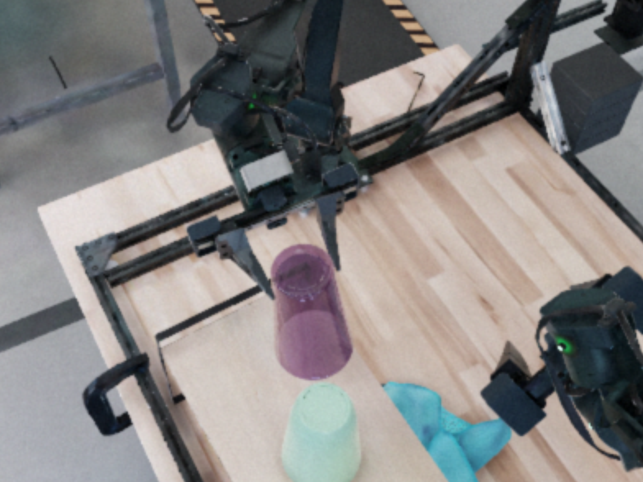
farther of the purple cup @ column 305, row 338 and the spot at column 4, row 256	the spot at column 4, row 256
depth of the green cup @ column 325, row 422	0.8 meters
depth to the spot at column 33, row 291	2.1 meters
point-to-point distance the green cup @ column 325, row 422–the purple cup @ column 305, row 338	0.1 meters
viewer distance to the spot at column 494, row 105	1.4 meters
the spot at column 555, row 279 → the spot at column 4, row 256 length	1.5 meters
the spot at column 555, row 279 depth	1.2 meters
